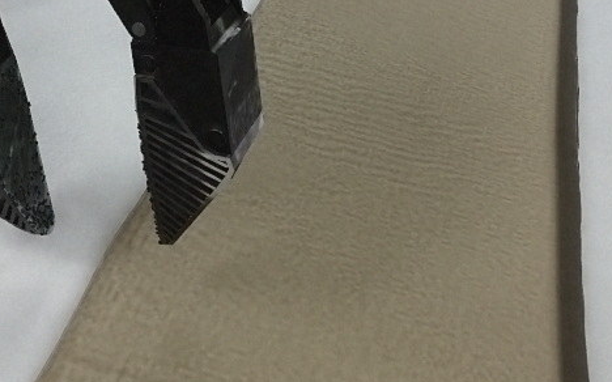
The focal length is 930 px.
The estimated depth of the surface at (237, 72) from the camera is 248 millimetres.
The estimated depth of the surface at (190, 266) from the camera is 315 millimetres.
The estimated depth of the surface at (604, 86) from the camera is 479 millimetres.
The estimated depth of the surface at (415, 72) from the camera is 448 millimetres.
